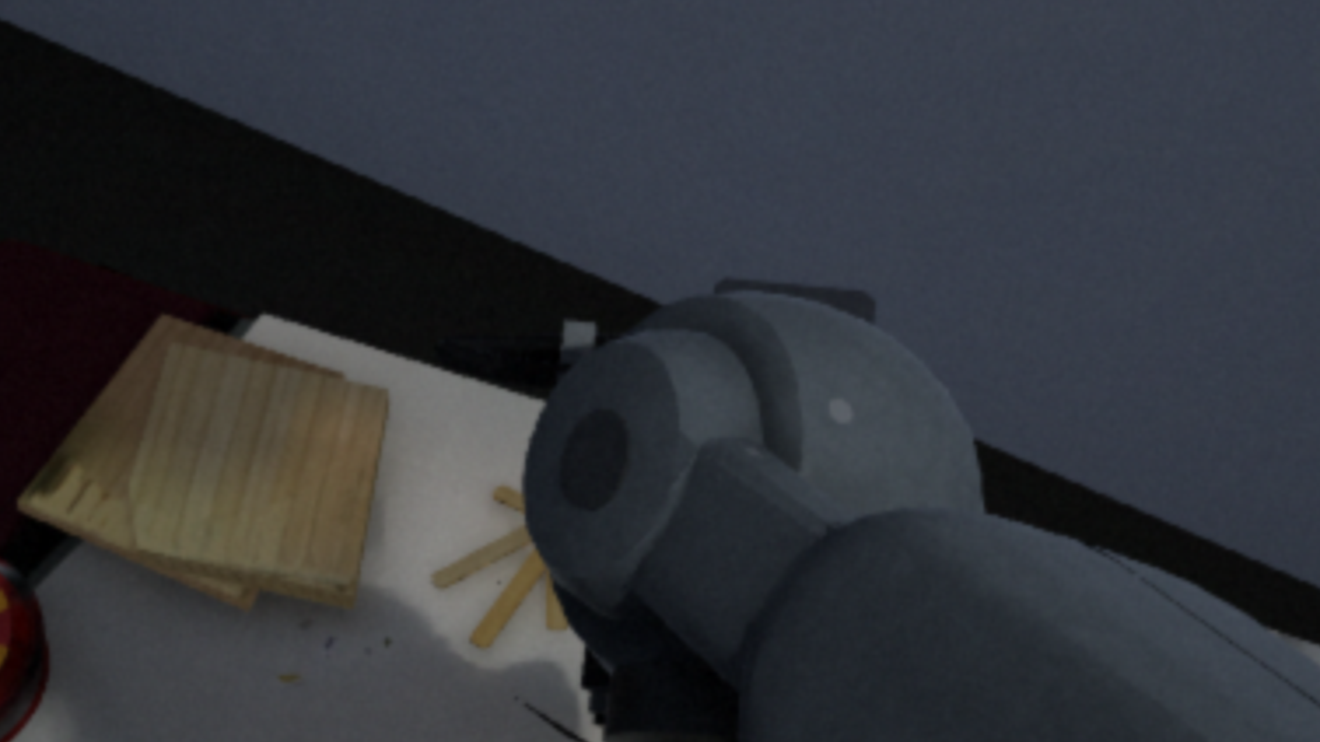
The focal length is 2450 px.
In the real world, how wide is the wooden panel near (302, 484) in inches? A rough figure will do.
4 inches
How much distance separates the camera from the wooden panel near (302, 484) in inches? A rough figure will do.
43 inches
